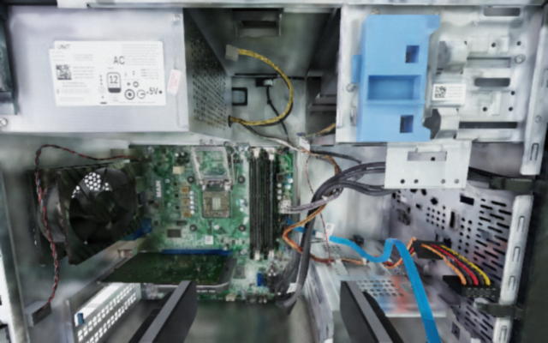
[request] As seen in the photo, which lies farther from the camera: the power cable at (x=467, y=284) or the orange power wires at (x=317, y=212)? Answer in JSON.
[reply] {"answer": "orange power wires"}
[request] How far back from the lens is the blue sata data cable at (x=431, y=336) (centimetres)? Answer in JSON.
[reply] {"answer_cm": 11.9}
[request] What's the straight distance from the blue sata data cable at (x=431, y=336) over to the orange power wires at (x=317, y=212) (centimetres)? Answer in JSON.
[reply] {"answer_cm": 13.9}
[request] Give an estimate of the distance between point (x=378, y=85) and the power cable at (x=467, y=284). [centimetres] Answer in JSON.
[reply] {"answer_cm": 14.1}
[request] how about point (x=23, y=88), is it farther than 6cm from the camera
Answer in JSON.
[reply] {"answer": true}
